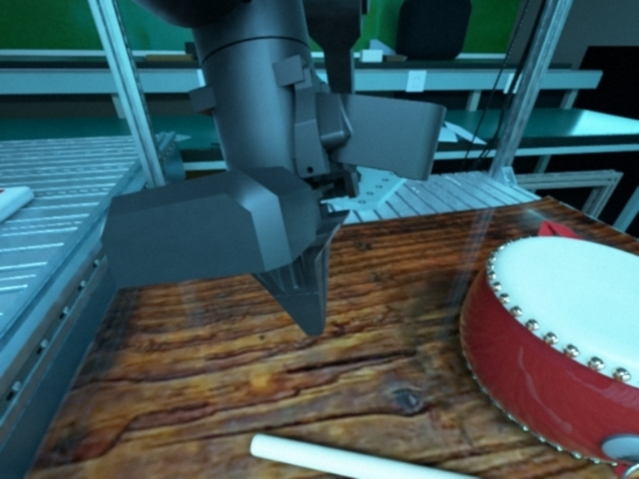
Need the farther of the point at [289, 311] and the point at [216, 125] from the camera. the point at [289, 311]
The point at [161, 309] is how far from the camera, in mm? 360 millimetres
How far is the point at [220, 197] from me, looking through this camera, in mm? 75 millimetres
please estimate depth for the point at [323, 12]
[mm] 345 millimetres
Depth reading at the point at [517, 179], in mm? 786 millimetres
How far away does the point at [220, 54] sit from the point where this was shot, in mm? 130 millimetres
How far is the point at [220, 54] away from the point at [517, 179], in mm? 872 millimetres
